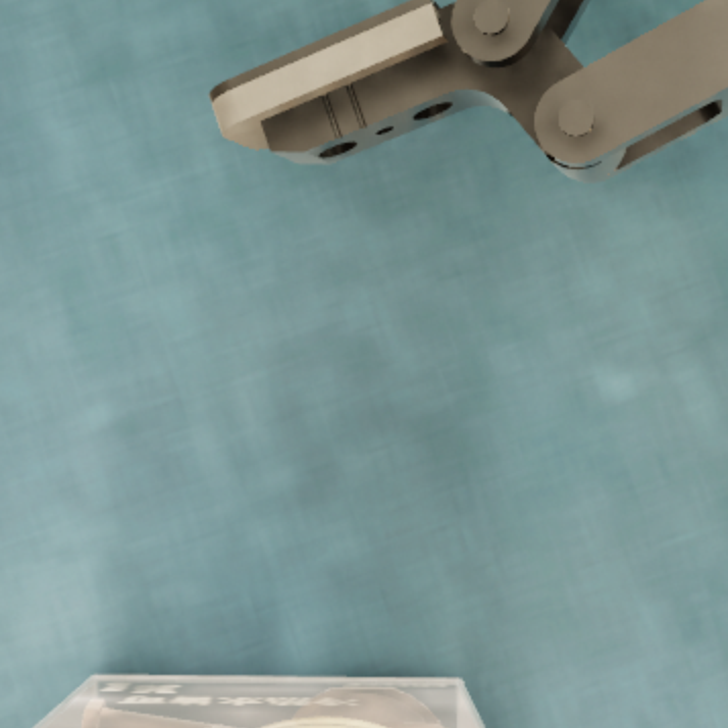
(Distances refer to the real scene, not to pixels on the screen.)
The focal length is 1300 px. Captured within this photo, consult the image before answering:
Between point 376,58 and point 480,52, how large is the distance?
0.016m

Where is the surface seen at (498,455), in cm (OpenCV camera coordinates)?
(3.0, 2.0, 28.9)

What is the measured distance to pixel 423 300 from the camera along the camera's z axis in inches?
11.45

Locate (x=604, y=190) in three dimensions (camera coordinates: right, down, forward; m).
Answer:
(0.054, -0.039, 0.293)

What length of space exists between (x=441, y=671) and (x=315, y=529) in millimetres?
42

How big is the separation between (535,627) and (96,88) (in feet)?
0.509

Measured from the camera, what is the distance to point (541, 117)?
0.183 meters

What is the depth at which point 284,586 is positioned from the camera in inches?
11.27

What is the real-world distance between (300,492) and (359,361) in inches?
1.25

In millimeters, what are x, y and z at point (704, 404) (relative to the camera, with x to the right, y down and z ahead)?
(76, 9, 290)

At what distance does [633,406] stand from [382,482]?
59mm

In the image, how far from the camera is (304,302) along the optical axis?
11.44 inches

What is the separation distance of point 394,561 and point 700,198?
10.7 cm

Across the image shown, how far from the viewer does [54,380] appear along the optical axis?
28.9 centimetres

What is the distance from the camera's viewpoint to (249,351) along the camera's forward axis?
0.290 metres

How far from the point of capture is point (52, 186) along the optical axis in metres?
0.292

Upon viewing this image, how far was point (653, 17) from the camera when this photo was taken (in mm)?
296

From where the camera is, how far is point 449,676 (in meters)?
0.285
